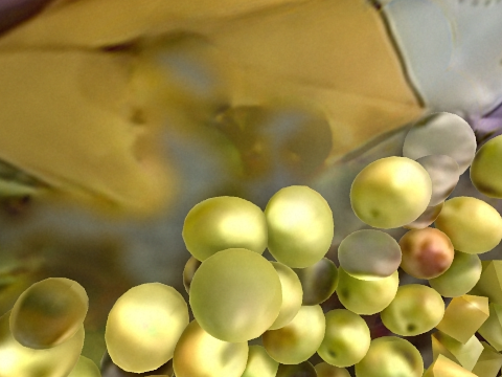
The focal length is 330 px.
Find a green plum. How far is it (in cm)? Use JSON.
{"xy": [243, 293], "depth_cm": 12.7}
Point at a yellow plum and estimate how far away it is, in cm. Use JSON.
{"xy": [24, 375], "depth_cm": 12.9}
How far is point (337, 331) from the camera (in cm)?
19.6
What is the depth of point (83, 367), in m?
0.166
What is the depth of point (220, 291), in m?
0.127
